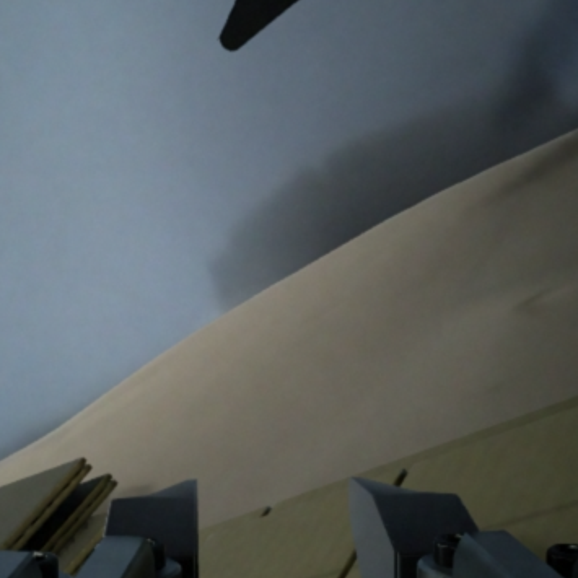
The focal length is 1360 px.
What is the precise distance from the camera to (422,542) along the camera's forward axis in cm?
17.7

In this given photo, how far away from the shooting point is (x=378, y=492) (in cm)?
20.2

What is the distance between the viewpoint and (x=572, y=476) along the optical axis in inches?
10.98

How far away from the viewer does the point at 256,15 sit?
1.458 ft

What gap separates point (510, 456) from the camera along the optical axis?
30.5 cm

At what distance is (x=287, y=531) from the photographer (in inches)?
13.92

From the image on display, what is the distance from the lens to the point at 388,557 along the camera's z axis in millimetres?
179

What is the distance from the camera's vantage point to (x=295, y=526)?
13.88 inches
